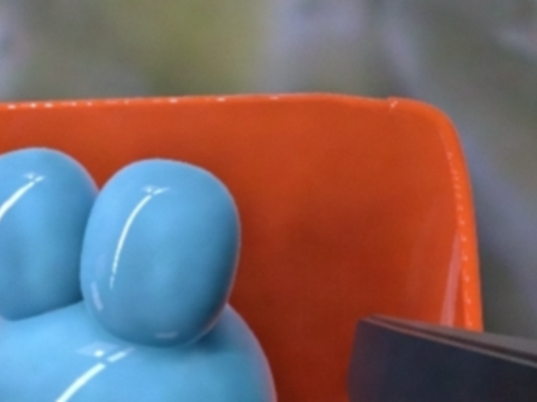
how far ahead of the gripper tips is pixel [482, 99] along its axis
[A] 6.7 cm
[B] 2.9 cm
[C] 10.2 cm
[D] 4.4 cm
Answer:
[A] 6.7 cm
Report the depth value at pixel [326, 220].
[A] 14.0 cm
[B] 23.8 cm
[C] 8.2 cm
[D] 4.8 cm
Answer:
[A] 14.0 cm
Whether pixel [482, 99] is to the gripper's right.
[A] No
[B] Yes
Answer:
[B] Yes
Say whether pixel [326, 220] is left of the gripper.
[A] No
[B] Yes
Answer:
[A] No
